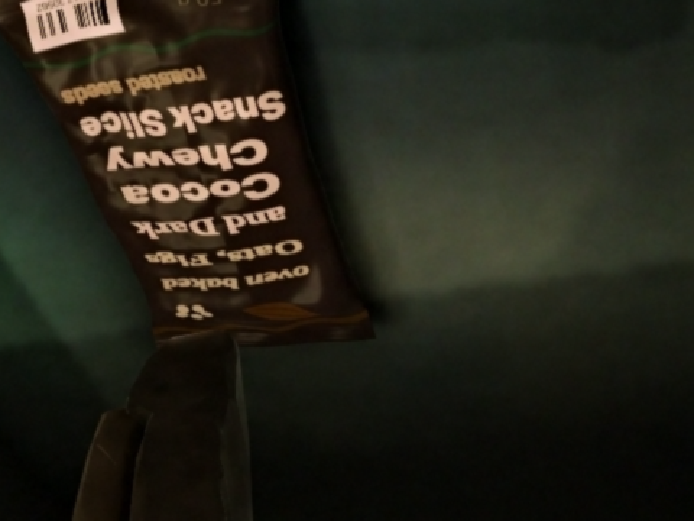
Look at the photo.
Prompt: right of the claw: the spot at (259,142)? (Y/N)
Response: N

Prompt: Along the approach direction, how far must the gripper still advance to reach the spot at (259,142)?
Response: 3.2 in

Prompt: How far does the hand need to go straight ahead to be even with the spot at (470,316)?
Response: 4.0 in

